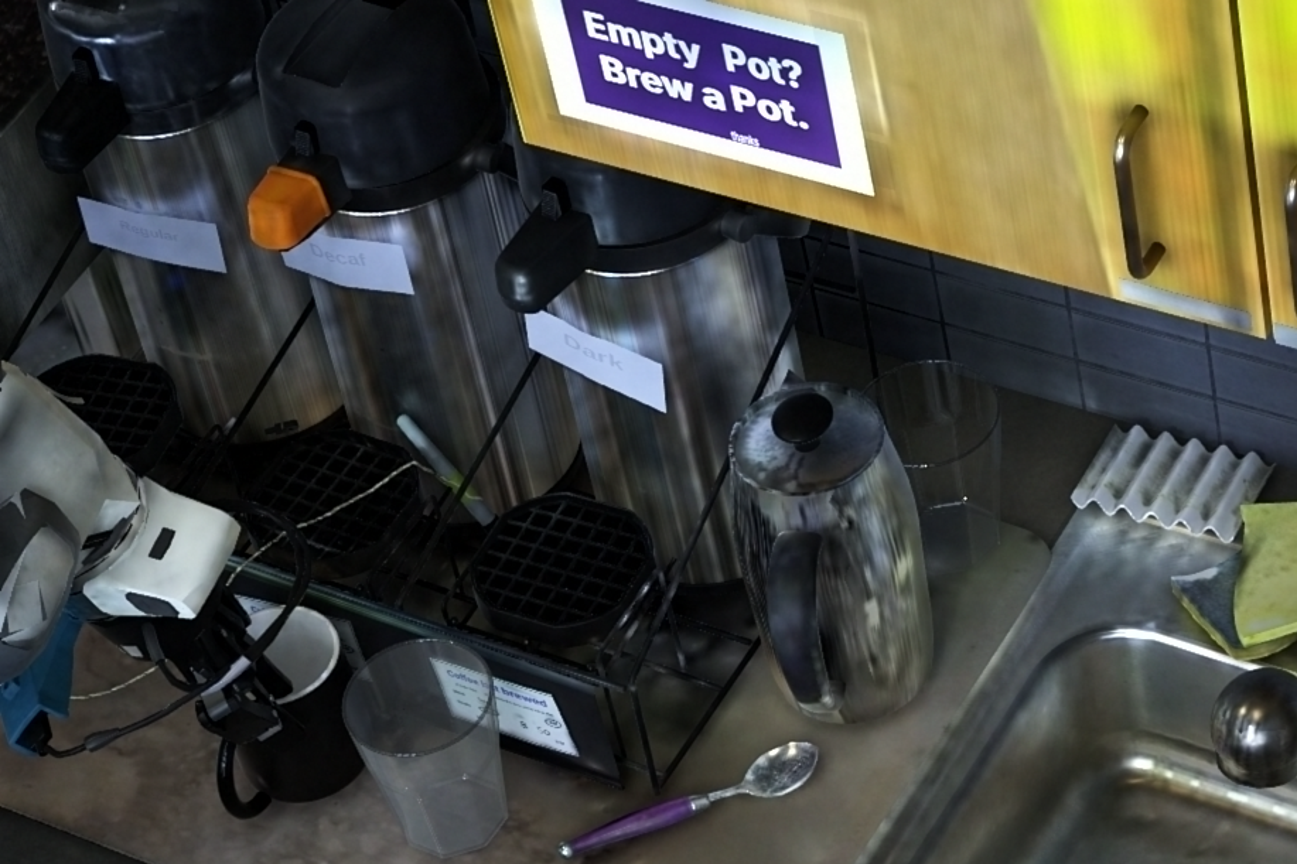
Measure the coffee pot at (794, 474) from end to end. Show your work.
Physical size ≈ 22.8 cm
Edge pixels: (794, 373), (864, 722)
Size in pixels = √((864 − 794)² + (722 − 373)²) = 356 px
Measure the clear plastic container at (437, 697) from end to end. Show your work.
Physical size ≈ 13.6 cm
Edge pixels: (391, 646), (491, 839)
Size in pixels = √((491 − 391)² + (839 − 646)²) = 217 px
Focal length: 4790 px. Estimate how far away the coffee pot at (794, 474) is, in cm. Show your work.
Depth = focal length × physical size / size in pixels = 4790 × 22.8 / 356 = 306.8 cm
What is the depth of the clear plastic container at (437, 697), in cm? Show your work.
Depth = focal length × physical size / size in pixels = 4790 × 13.6 / 217 = 300.2 cm
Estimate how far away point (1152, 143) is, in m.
2.428
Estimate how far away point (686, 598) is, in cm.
306.5
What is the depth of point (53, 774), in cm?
304.8
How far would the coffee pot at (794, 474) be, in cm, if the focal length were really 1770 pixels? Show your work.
Depth = focal length × physical size / size in pixels = 1770 × 22.8 / 356 = 113.4 cm
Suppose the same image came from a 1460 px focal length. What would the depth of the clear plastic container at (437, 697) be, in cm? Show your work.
Depth = focal length × physical size / size in pixels = 1460 × 13.6 / 217 = 91.5 cm
